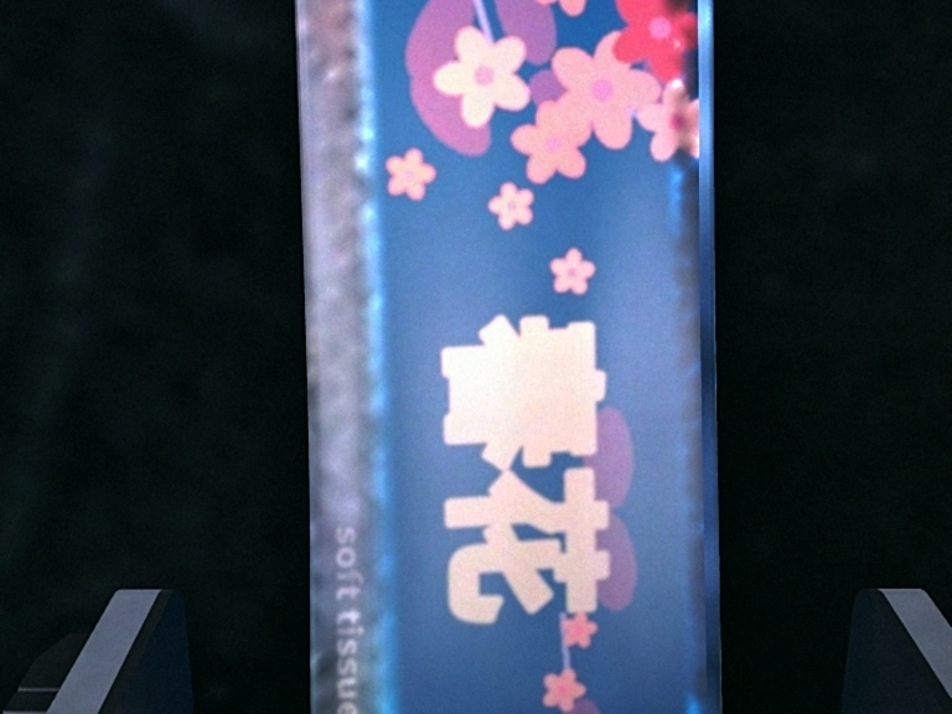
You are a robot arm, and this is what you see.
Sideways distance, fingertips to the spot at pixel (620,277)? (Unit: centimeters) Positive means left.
-1.2

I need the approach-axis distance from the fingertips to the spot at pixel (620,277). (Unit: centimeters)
0.7

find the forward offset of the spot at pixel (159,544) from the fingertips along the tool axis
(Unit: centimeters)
2.7

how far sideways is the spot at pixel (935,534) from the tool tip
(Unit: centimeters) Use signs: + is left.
-6.4

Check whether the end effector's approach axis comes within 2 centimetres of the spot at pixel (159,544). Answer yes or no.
No

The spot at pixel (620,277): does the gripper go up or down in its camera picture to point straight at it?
up

